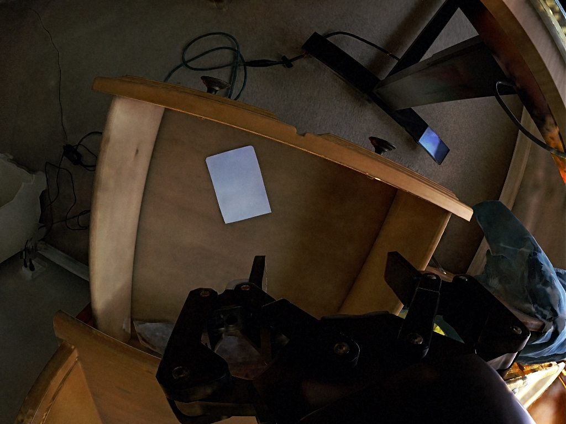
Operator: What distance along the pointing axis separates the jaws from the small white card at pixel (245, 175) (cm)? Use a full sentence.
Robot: The approach depth from the fingertips to the small white card at pixel (245, 175) is about 14.3 centimeters.
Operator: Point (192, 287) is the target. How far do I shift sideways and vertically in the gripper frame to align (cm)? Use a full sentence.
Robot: The alignment correction needed for point (192, 287) in the end effector's frame is 15.9 centimeters left and 11.6 centimeters down.
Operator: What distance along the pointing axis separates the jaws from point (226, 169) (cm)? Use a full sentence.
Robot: The approach depth from the fingertips to point (226, 169) is about 14.2 centimeters.
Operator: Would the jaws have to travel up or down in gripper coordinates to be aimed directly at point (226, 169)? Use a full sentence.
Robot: In the gripper's frame, pointing straight at point (226, 169) requires the gripper to move up.
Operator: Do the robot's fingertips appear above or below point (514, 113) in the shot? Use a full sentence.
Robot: The robot's fingertips appear below point (514, 113) in the shot.
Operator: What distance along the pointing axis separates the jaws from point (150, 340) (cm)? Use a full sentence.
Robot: The approach depth from the fingertips to point (150, 340) is about 11.8 centimeters.
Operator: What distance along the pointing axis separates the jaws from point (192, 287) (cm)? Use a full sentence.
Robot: The approach depth from the fingertips to point (192, 287) is about 14.6 centimeters.
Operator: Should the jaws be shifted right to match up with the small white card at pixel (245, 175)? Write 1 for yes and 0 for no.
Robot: 0
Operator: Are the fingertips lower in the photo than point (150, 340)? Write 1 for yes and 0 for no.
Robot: 0.
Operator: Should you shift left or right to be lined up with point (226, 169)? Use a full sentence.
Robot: Compared with the jaws, point (226, 169) is off to the left.
